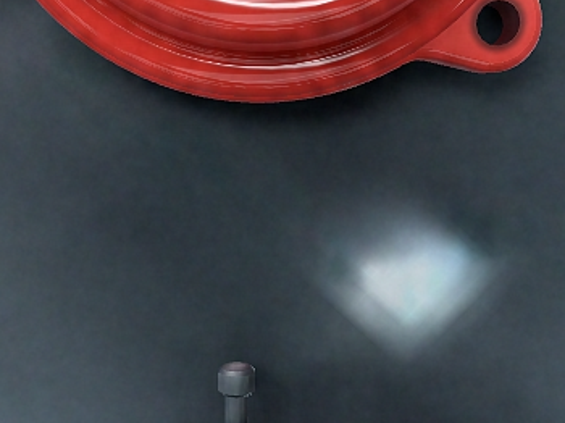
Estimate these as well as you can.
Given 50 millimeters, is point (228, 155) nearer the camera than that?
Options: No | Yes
No
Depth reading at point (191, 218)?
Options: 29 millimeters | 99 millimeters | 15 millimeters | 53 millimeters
99 millimeters
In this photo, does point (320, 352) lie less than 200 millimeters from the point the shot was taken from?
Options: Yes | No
Yes
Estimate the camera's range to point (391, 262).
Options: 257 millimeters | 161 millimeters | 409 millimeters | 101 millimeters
101 millimeters
